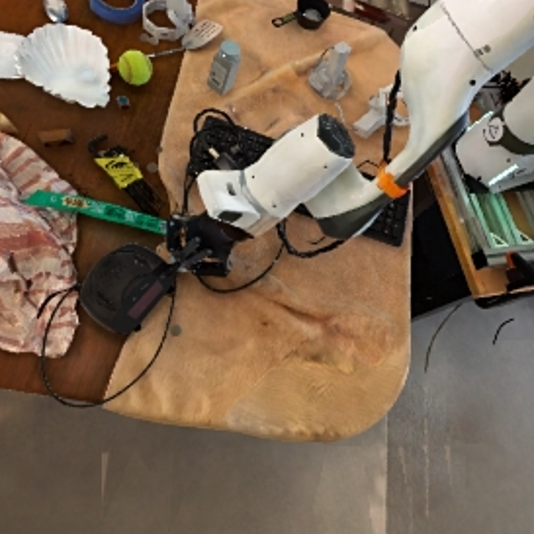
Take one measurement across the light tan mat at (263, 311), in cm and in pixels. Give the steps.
Real span ≈ 47.8 cm
Opposite edges: (153, 310), (410, 314)
Apparent span = √((410 − 153)² + (314 − 310)²) = 257 px
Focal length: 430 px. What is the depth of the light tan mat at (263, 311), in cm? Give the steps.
Depth = focal length × real span ÷ apparent span = 430 × 47.8 ÷ 257 = 80.0 cm
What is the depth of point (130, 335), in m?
0.69
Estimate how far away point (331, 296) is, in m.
0.80
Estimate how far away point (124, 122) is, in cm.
83.4
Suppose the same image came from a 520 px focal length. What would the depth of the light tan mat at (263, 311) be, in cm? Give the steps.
Depth = focal length × real span ÷ apparent span = 520 × 47.8 ÷ 257 = 96.7 cm
